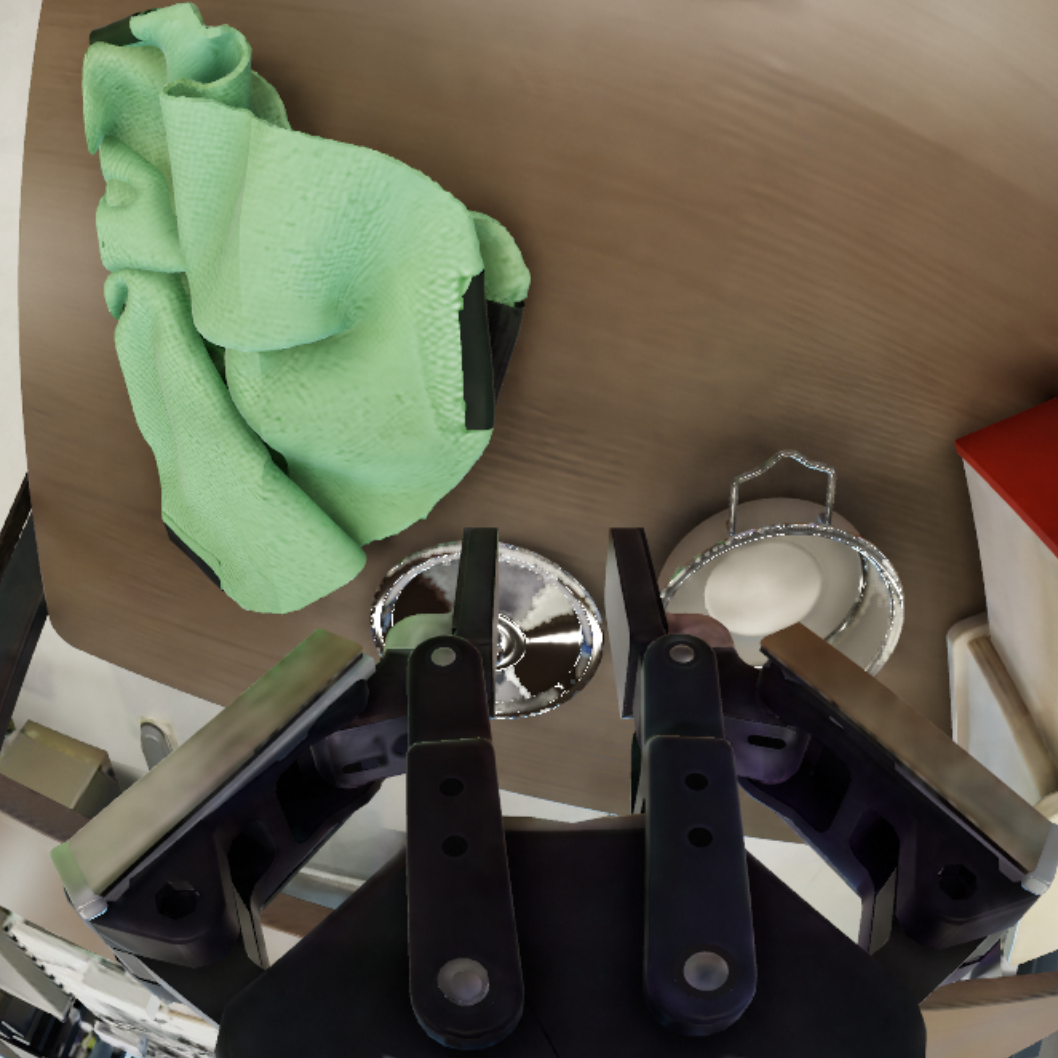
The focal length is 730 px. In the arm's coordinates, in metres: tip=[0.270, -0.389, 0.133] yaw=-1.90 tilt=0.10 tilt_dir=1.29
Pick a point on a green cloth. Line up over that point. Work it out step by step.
Green cloth: at (296, 405)
Spot straight below the gripper: (569, 390)
Gap right in the image ≈ -0.080 m
Gap up in the image ≈ 0.010 m, after correcting for the viewing angle (in raw pixels, the point is below the landing spot)
Image right, in the arm's axes = (cos(yaw), sin(yaw)) = (cos(-1.90), sin(-1.90)) = (-0.323, -0.946)
Image up, in the arm's axes = (-sin(yaw), cos(yaw)) = (0.946, -0.323)
Move = gap right · image right + gap up · image up = -0.080 · (-0.323, -0.946) + 0.010 · (0.946, -0.323) = (0.035, 0.072) m
Target = tip + move = (0.270, -0.389) + (0.035, 0.072) = (0.305, -0.317) m
Length of the move = √(0.035² + 0.072²) = 0.080 m
Already lined up (within 0.02 m)? 0.080 ≥ 0.02, so no
